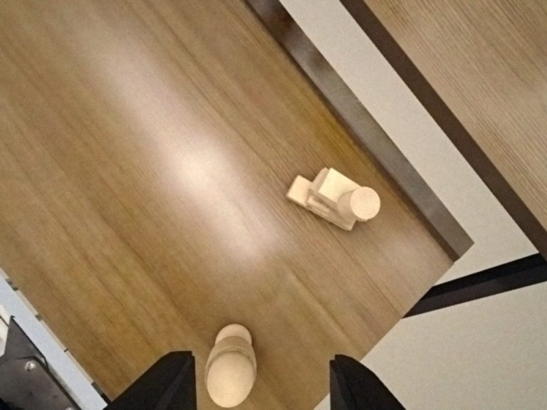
Between the light wooden block near 330,211 and the wooden cup near 239,343, which is at greater depth?
=> Farther: the light wooden block
As seen in the photo, which lies farther from the camera: the spot at 176,149 or the light beige ball near 221,379?
=> I'd go with the spot at 176,149.
So how far away from us is the light wooden cylinder near 367,199 in this picture in inches? Roughly is fine.
=> Close to 8 inches.
